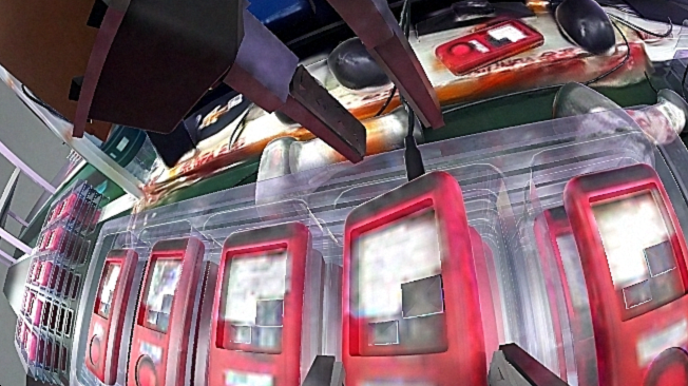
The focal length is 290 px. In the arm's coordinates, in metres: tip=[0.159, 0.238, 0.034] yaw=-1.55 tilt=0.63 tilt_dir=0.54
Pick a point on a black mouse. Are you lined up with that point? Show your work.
Black mouse: at (600, 34)
Where the gripper would land if it went straight down: (425, 379)
Gap right in the picture ~ 0.207 m
Gap up in the picture ~ 0.239 m
Picture right, in the arm's axes = (cos(yaw), sin(yaw)) = (cos(-1.55), sin(-1.55)) = (0.021, -1.000)
Picture up, in the arm's axes = (-sin(yaw), cos(yaw)) = (1.000, 0.021)
Move = gap right * picture right + gap up * picture up = 0.207 * (0.021, -1.000) + 0.239 * (1.000, 0.021) = (0.243, -0.202) m
New position = tip + move = (0.159, 0.238) + (0.243, -0.202) = (0.402, 0.036) m
Length of the move = sqrt(0.243**2 + (-0.202)**2) = 0.316 m
Lined up (within 0.02 m)? 0.316 >= 0.02, so no
